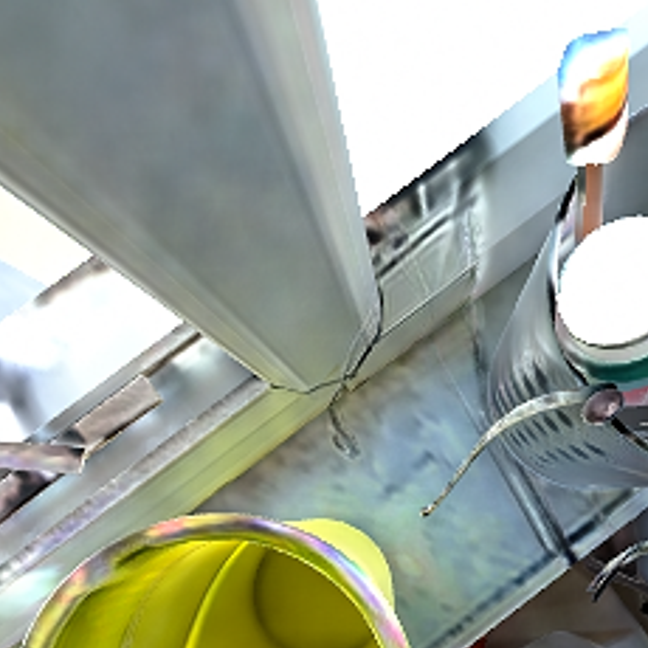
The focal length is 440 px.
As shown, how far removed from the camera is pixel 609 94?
0.096 meters

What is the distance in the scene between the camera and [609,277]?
0.096m

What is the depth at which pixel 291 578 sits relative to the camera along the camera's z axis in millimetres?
226

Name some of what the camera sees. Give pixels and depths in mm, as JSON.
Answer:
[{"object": "toothpaste tube", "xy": [607, 280], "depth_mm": 96}]

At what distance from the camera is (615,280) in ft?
0.312
